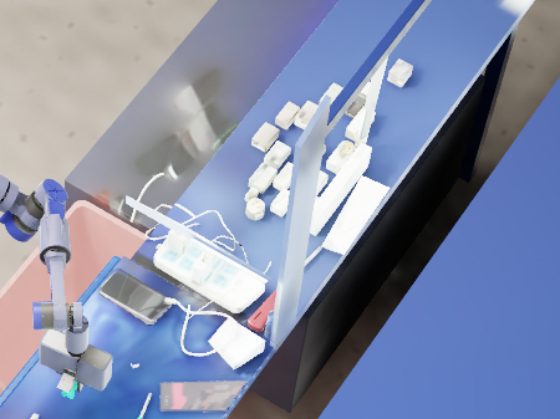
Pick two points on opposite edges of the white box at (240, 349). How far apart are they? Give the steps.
Real size ≈ 9.0 cm
Opposite edges: (229, 364), (253, 333)
Size in the image = √((253 - 229)² + (364 - 333)²) = 39 px
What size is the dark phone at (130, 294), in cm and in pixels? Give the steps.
Real size ≈ 15.0 cm
Opposite edges: (107, 279), (162, 314)
Size in the image = √((162 - 107)² + (314 - 279)²) = 65 px
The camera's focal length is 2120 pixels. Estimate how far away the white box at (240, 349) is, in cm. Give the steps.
Distance = focal length · real size / size in the image = 2120 · 9.0 / 39 = 489.2 cm
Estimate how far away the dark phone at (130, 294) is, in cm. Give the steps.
Distance = focal length · real size / size in the image = 2120 · 15.0 / 65 = 489.2 cm
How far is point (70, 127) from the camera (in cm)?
583.3
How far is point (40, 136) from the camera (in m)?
5.809
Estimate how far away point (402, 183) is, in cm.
525.8
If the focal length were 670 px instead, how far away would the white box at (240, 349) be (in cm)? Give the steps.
Distance = focal length · real size / size in the image = 670 · 9.0 / 39 = 154.6 cm
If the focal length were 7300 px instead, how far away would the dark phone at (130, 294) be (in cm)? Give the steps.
Distance = focal length · real size / size in the image = 7300 · 15.0 / 65 = 1684.6 cm
